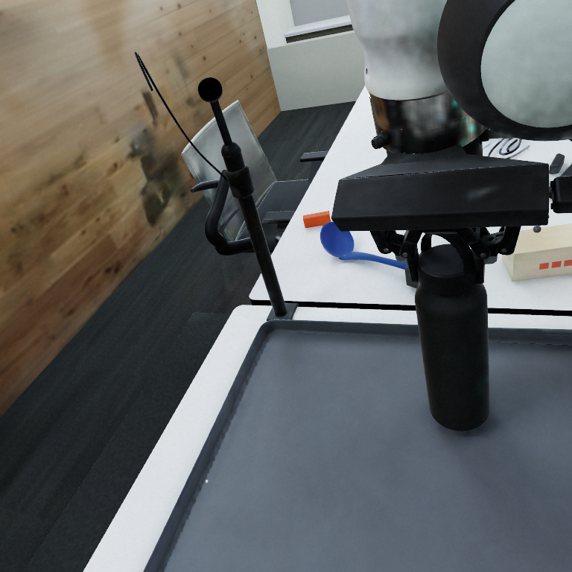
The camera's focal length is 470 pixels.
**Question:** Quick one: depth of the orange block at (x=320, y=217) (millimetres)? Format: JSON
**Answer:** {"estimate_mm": 1102}

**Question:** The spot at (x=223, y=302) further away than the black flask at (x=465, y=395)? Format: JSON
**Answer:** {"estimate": true}

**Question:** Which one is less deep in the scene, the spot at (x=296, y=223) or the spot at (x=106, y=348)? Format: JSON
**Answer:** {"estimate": "spot at (x=296, y=223)"}

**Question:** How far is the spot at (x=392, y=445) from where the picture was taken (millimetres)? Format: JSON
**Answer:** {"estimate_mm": 612}

